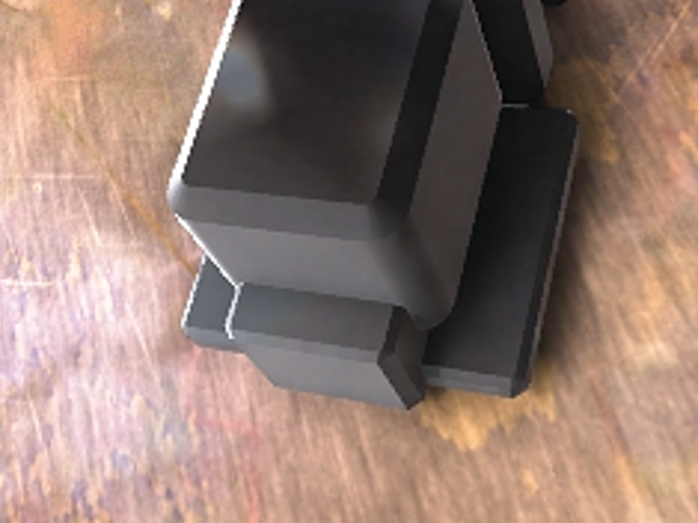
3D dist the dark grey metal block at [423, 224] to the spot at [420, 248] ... 0.007m
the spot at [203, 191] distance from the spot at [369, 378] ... 0.087m
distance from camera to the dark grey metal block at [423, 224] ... 0.370m
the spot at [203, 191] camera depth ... 0.370m
